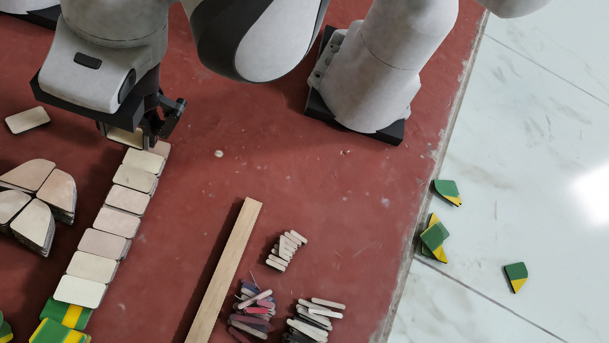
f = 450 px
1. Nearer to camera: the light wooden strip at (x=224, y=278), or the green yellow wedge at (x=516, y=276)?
the light wooden strip
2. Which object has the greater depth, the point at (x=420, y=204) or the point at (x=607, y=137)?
the point at (x=607, y=137)
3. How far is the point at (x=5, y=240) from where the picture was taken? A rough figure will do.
approx. 53 cm
